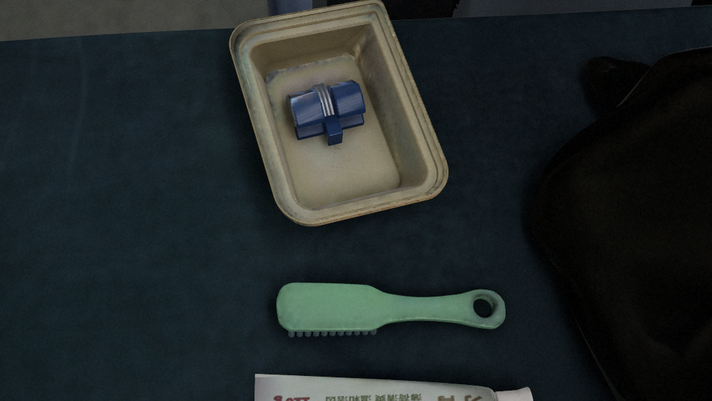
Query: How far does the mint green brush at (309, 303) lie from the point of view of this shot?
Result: 0.495 m.
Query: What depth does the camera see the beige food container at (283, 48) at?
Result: 0.583 m.
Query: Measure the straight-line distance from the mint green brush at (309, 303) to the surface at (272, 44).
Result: 0.213 m.
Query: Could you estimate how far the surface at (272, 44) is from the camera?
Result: 0.572 m.
